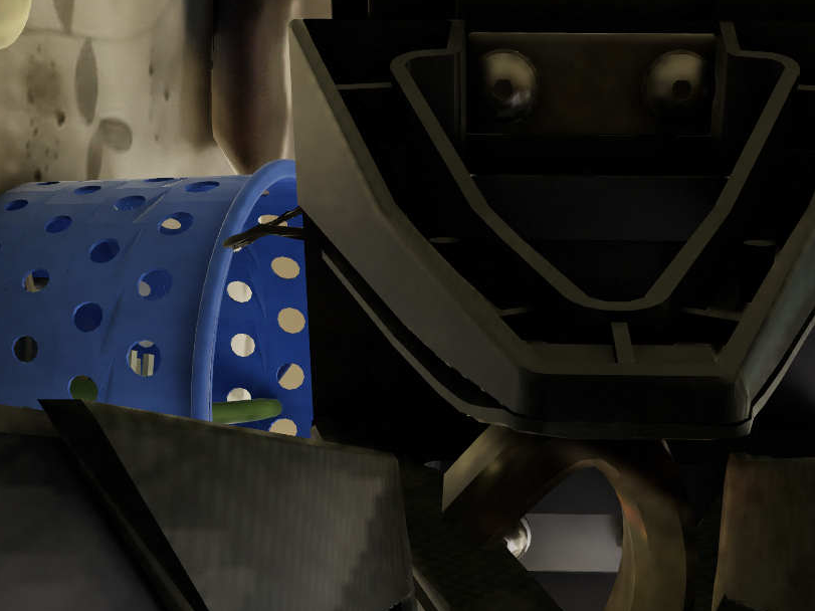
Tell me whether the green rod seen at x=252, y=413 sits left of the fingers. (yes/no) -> yes
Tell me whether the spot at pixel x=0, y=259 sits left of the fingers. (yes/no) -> yes
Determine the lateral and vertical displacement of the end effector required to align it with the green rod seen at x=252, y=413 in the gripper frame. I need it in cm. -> left by 10.1, down by 11.7
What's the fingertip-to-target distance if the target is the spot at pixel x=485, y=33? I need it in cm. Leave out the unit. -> 7.0
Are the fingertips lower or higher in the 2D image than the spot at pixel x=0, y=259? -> lower
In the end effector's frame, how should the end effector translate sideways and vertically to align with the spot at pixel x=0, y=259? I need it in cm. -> left by 16.6, down by 4.1
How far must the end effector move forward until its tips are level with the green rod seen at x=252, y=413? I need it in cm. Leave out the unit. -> 38.7
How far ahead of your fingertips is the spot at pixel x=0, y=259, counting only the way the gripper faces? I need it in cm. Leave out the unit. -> 31.8
